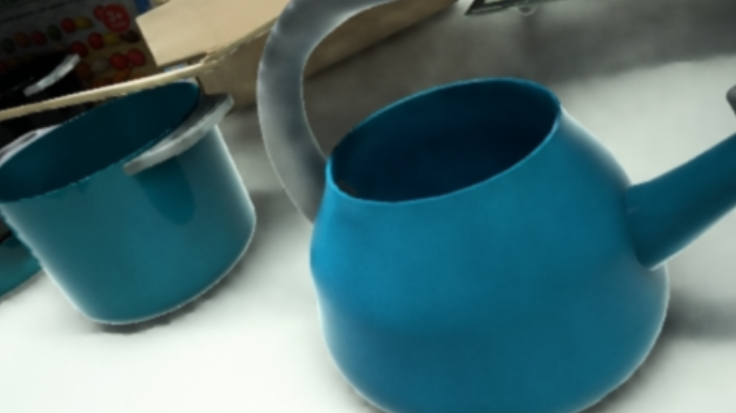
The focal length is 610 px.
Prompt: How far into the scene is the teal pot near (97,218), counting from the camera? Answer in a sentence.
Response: The camera is 261 mm from the teal pot near (97,218).

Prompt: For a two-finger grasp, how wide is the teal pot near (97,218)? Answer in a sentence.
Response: I'd estimate 102 mm.

